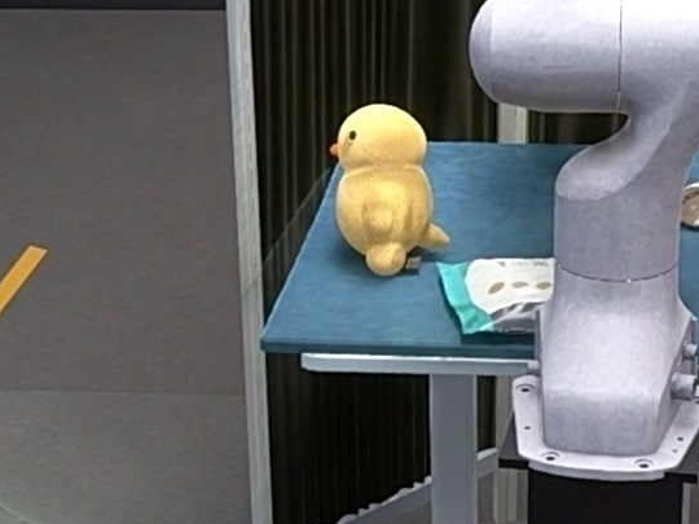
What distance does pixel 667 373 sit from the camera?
156.9 centimetres

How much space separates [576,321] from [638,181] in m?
0.138

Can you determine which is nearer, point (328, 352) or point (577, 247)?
point (577, 247)

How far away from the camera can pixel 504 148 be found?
7.689ft

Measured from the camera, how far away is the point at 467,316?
5.969 ft

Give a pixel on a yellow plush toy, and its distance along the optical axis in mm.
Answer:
(382, 140), 1947 mm

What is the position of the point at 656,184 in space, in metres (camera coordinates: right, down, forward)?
(0.261, -0.066, 1.546)

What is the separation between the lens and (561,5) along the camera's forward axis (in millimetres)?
1513

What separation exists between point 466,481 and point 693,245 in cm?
39.1

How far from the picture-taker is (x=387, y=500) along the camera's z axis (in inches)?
106.15

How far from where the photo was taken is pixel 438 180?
2239 mm

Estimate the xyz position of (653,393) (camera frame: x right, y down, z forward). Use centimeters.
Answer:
(25.8, 11.2, 154.8)

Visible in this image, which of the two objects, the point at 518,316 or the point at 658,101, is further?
the point at 518,316

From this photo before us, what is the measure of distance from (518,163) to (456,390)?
13.29 inches

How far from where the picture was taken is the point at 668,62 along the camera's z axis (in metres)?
1.497

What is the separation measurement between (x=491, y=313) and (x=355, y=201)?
0.230 m

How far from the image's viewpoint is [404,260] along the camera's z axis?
1.967 m
